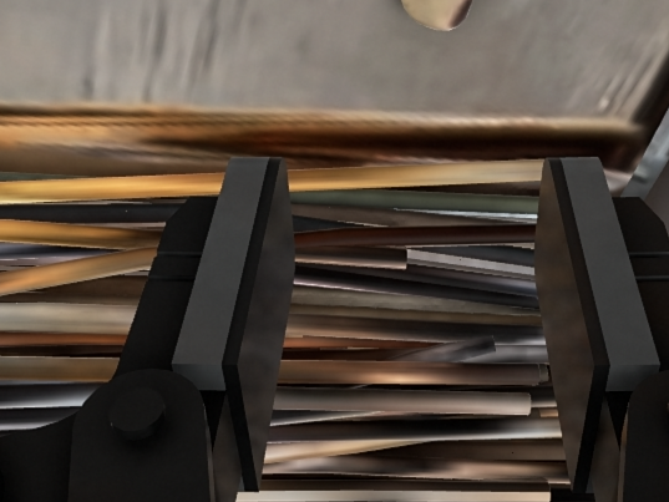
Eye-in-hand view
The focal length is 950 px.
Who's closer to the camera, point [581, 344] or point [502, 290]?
point [581, 344]

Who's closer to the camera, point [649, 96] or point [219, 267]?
point [219, 267]

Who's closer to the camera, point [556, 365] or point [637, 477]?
point [637, 477]

